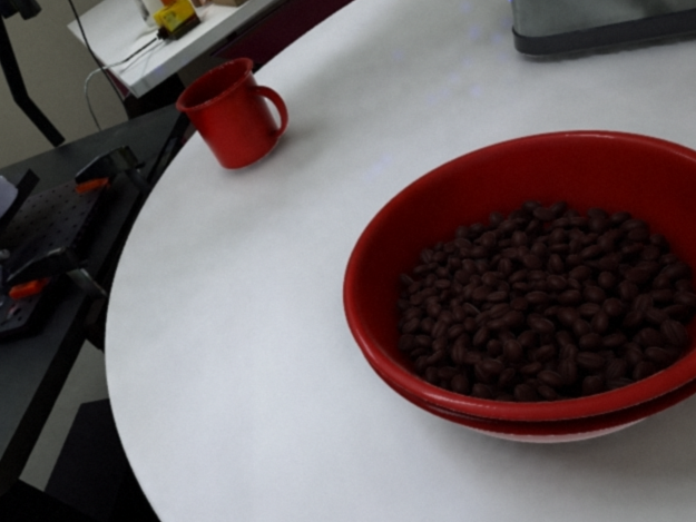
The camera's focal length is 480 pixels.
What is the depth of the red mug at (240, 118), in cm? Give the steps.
Actual span ≈ 11.5 cm
Edge pixels: (207, 73), (267, 153)
Span in pixels = √((267 − 207)² + (153 − 73)²) = 100 px
Depth = focal length × actual span ÷ span in pixels = 480 × 11.5 ÷ 100 = 55.2 cm
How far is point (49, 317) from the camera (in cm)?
53.5
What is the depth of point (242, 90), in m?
0.485
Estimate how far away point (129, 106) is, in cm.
117.5
